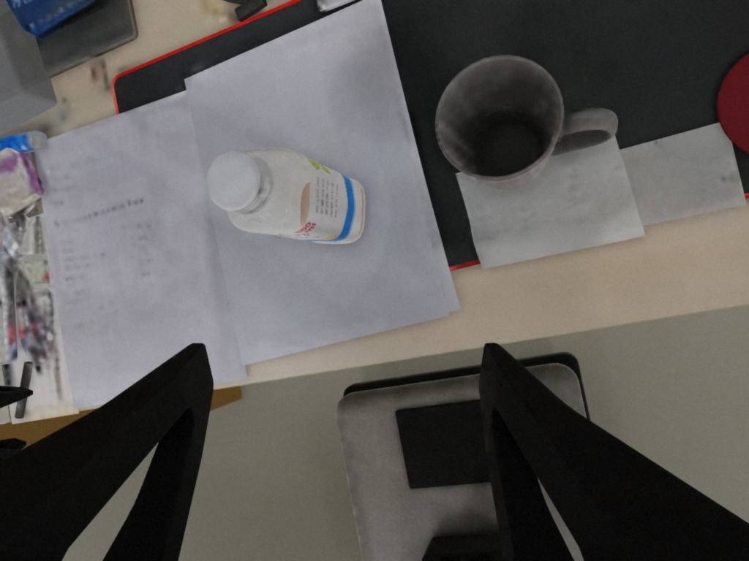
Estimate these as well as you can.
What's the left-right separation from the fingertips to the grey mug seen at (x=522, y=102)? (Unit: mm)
It's 121 mm right.
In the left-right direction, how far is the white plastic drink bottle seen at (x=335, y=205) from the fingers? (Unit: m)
Looks like 0.024 m left.
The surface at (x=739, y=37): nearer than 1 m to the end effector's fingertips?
yes
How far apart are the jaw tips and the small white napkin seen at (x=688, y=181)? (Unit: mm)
About 395 mm straight-line.
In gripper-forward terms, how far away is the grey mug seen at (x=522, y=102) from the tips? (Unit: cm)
I'd say 33.3 cm.
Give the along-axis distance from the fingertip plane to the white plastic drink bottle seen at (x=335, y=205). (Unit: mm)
Estimated 291 mm.
